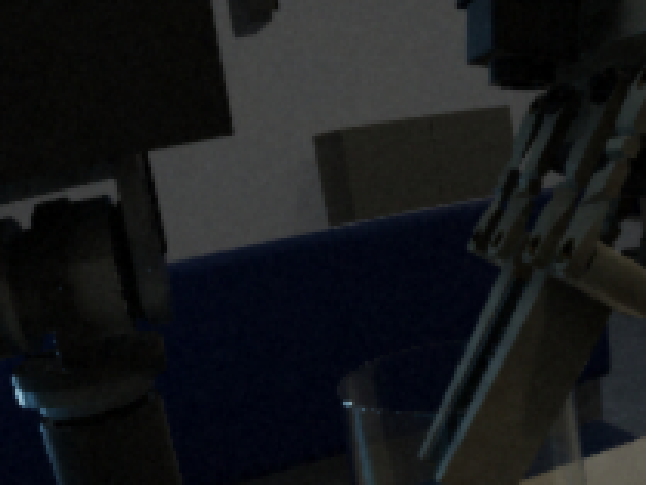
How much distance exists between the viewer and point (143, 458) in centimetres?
56.6

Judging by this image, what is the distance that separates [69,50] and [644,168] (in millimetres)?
396

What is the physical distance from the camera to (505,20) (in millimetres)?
179

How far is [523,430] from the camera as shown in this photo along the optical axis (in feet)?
0.606

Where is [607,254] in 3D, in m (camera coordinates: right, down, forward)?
(0.061, 0.002, 0.161)

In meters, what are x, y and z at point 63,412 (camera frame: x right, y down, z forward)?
(-0.195, 0.123, 0.552)

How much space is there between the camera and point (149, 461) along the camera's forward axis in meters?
0.570

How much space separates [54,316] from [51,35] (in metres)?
0.197

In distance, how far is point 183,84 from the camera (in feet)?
1.614

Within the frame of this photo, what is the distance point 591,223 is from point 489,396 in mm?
50

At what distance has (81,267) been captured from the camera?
1.754ft

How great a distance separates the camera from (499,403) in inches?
7.21

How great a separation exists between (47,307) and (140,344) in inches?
3.32

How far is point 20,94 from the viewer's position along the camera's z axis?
473 mm

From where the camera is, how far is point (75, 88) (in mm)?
479

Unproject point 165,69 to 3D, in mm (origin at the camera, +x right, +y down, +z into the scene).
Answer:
(-100, -112, 488)
